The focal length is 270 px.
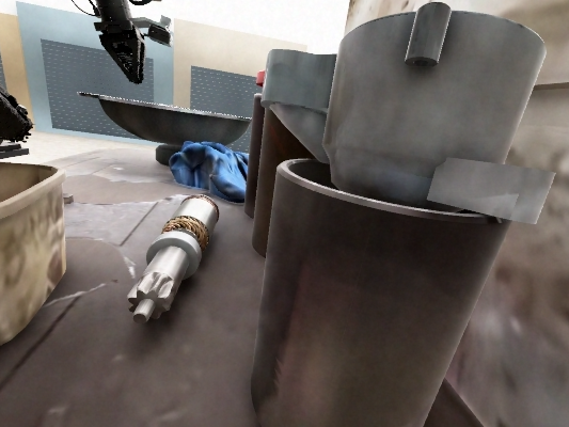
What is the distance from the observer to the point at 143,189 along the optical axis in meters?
0.46

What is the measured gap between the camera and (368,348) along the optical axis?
0.09 meters

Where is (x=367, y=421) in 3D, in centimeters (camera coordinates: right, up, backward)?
(3.2, -7.8, -10.2)

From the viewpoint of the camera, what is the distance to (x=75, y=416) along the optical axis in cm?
12.9

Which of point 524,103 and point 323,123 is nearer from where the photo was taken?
point 524,103

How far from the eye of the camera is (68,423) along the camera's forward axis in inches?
4.98

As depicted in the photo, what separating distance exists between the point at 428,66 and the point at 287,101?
69 mm

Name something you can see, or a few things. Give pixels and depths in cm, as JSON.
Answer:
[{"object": "wide grey dish", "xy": [171, 127], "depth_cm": 54.9}, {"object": "blue rag", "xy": [220, 163], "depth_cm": 48.2}, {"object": "grey motor housing", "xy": [420, 120], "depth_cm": 8.5}]

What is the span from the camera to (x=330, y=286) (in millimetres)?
90

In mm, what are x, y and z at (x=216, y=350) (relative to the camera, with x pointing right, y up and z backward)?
(-43, -87, -173)

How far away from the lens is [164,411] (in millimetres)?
136

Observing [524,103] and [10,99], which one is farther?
[10,99]

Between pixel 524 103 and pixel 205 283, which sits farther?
pixel 205 283

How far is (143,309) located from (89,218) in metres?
0.23

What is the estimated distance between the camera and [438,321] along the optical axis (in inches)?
3.48

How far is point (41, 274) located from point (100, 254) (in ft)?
0.24

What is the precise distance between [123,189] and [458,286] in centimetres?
47.9

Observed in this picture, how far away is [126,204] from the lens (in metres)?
0.38
